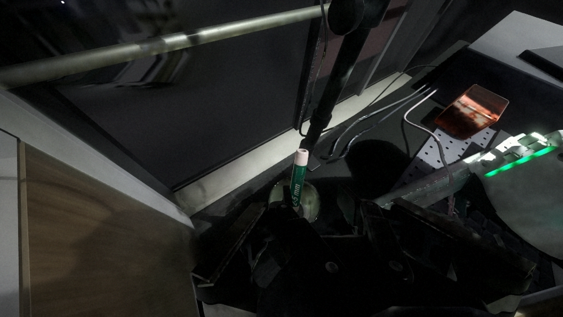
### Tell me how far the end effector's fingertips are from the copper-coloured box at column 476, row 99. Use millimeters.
From the end effector fingertips to the copper-coloured box at column 476, row 99 it is 437 mm.

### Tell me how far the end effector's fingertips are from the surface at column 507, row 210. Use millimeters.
From the end effector fingertips to the surface at column 507, row 210 it is 296 mm.

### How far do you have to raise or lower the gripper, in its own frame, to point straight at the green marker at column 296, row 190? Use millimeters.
The up/down move of the end effector in its own frame that lines it up with the green marker at column 296, row 190 is 24 mm down.

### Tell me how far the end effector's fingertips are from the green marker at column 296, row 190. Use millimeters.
From the end effector fingertips to the green marker at column 296, row 190 it is 59 mm.

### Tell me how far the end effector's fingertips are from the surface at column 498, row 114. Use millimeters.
From the end effector fingertips to the surface at column 498, row 114 it is 438 mm.

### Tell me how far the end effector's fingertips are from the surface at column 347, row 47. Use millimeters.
From the end effector fingertips to the surface at column 347, row 47 it is 150 mm.

